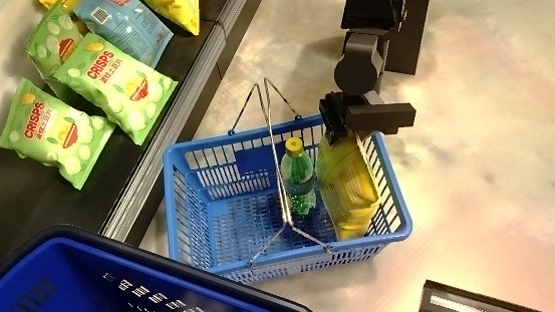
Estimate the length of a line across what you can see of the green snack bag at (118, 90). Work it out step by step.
Physical size ≈ 19.9 cm
Endpoints: (67, 60), (159, 114)
Apparent size = sqrt((159 - 67)^2 + (114 - 60)^2) = 107 px
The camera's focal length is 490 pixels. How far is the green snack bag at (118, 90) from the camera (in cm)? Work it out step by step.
Depth = focal length * physical size / apparent size = 490 * 19.9 / 107 = 91.1 cm
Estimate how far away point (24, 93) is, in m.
0.915
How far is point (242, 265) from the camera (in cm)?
79.8
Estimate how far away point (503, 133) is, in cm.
105.3
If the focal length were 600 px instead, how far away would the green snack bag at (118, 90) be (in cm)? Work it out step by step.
Depth = focal length * physical size / apparent size = 600 * 19.9 / 107 = 111.6 cm
